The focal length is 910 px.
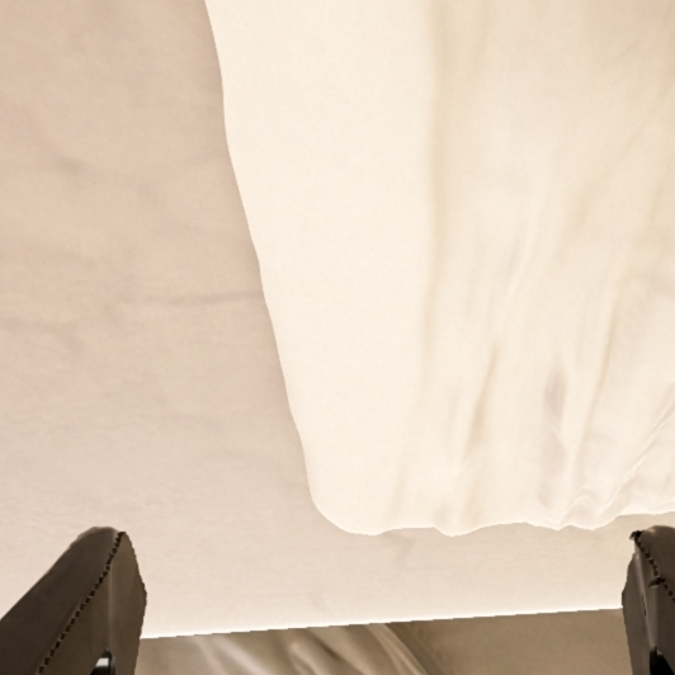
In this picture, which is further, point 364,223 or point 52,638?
point 364,223

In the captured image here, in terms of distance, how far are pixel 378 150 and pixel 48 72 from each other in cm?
9.6

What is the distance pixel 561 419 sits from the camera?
0.381 meters

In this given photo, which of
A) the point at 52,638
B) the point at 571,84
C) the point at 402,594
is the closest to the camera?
the point at 52,638

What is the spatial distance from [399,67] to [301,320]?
0.409ft

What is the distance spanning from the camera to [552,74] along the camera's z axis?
0.806 feet

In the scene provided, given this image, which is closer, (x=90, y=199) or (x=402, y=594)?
(x=90, y=199)

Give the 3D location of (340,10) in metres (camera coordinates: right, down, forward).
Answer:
(0.001, -0.082, 0.229)

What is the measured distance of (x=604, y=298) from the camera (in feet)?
1.082

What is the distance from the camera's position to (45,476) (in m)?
0.449

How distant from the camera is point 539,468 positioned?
0.435 metres

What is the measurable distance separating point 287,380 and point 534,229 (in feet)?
0.437

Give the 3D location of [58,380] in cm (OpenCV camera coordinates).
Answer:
(-11.5, 1.8, 38.4)

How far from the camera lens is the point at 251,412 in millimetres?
408

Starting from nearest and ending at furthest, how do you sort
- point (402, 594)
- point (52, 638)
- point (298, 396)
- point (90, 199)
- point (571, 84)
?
point (52, 638) → point (571, 84) → point (90, 199) → point (298, 396) → point (402, 594)

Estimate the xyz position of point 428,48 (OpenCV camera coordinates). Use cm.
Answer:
(2.3, -7.4, 23.3)

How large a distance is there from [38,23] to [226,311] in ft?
0.428

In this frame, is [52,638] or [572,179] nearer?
[52,638]

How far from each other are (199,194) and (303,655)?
89.4 centimetres

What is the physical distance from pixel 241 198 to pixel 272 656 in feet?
2.939

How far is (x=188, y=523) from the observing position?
0.494 meters

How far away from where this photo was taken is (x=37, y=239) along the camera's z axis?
12.50 inches

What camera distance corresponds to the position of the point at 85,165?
0.956 ft
